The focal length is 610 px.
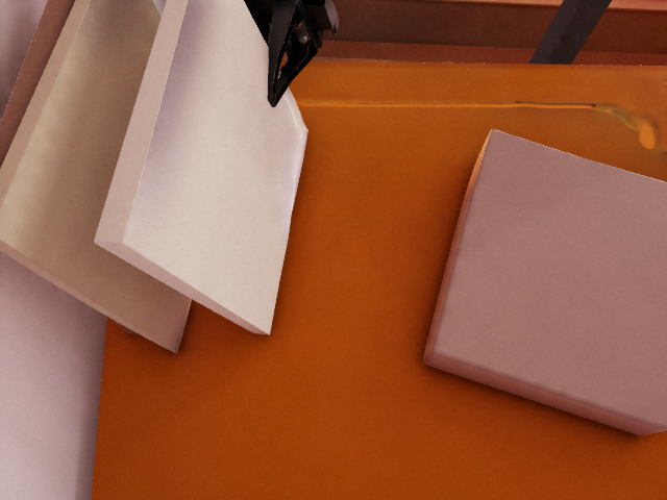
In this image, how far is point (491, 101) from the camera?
685 millimetres

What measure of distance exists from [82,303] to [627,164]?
575 mm

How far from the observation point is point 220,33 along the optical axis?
41.8 cm

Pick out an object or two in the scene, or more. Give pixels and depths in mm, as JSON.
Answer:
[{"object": "book", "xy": [175, 201], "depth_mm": 372}]

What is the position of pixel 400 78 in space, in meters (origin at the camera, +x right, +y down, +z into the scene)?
(0.076, -0.194, 0.687)

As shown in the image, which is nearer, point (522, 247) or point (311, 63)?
point (522, 247)

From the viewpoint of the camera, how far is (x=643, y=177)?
601 millimetres

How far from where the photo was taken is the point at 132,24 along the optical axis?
16.61 inches

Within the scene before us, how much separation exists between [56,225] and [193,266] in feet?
0.28

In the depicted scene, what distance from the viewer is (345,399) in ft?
1.76

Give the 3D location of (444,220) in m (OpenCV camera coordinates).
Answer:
(0.113, -0.030, 0.618)

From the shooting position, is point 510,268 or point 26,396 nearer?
point 26,396

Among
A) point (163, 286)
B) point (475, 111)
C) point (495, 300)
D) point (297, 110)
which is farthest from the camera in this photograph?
point (475, 111)

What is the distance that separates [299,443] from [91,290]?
22.4 centimetres

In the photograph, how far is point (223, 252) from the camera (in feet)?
1.45

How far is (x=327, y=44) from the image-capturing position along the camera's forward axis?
1.49m

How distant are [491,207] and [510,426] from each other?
7.88 inches

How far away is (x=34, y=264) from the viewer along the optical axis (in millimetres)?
346
